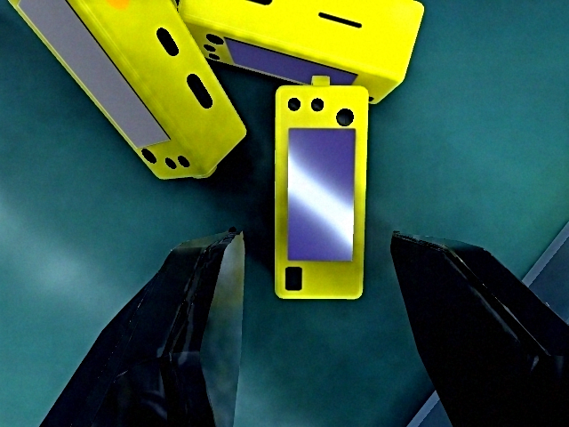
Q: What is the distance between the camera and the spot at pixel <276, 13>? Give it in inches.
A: 3.1 in.
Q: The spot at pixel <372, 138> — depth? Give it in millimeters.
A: 107 mm.
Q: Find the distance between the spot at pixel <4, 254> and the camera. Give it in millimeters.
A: 110 mm.
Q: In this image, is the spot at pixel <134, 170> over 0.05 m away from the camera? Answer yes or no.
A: Yes.
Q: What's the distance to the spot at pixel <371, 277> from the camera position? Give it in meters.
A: 0.111 m.
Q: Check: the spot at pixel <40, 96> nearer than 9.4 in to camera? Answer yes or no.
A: Yes.
